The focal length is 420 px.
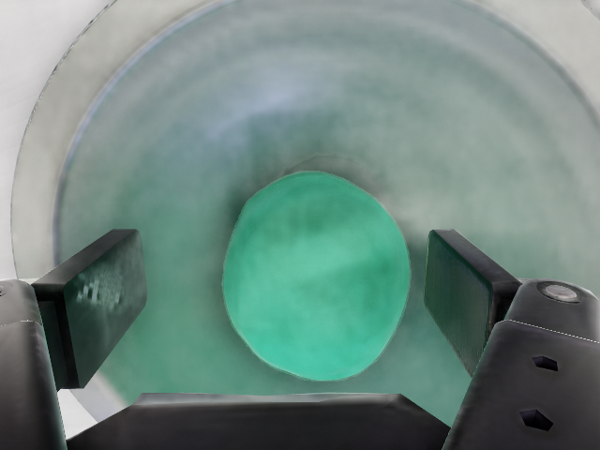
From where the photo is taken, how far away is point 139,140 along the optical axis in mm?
118

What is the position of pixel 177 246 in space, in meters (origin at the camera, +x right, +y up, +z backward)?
(-0.044, -0.008, -0.150)

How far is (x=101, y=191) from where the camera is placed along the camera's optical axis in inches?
4.57

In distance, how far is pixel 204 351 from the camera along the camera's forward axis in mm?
153

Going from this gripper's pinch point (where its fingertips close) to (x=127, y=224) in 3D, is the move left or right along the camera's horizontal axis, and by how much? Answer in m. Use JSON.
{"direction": "left", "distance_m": 0.049}

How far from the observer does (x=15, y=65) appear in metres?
0.092

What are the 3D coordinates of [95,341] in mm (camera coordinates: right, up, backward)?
(-42, -24, -85)

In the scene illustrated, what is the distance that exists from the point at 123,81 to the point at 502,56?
8.6cm

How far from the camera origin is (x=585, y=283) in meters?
0.114

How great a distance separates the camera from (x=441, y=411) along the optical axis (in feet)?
0.468

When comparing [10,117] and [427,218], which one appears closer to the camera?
[10,117]

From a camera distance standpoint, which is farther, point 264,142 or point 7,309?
point 264,142

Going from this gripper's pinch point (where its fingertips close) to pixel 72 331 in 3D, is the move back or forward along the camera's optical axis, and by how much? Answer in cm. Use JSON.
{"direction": "back", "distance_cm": 4.4}

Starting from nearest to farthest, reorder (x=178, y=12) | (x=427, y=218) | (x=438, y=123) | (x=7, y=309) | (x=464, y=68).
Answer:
(x=7, y=309) < (x=178, y=12) < (x=464, y=68) < (x=438, y=123) < (x=427, y=218)

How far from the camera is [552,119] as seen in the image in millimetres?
102

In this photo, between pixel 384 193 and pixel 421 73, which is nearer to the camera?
pixel 421 73

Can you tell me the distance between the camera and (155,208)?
138mm

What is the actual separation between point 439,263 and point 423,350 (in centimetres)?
6.7

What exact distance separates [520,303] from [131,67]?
8.7 centimetres

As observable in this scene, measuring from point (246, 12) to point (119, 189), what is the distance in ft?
0.206

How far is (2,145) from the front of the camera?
9.9 centimetres

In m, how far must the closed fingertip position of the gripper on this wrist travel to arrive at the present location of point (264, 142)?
0.048

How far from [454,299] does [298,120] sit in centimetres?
8.3

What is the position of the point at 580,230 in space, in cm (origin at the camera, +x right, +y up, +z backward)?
(7.6, -0.1, -11.2)

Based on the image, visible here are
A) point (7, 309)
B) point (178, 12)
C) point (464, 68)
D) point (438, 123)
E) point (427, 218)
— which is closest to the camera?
point (7, 309)

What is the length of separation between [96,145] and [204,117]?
3.6 cm

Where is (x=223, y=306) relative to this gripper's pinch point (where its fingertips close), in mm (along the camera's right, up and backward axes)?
(-25, -24, -41)
